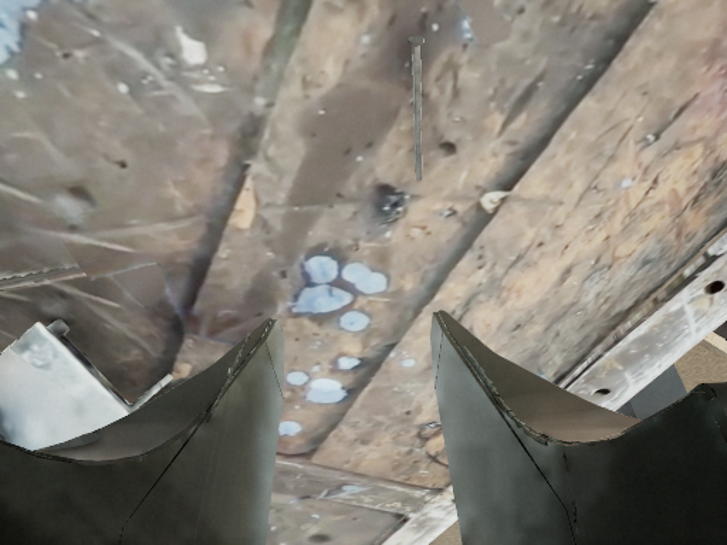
- more distant: point (x=526, y=310) or the nail at pixel (x=418, y=102): point (x=526, y=310)
- larger camera distance point (x=325, y=416) or point (x=110, y=240): point (x=325, y=416)
- farthest of point (x=476, y=124) and point (x=263, y=332): point (x=476, y=124)
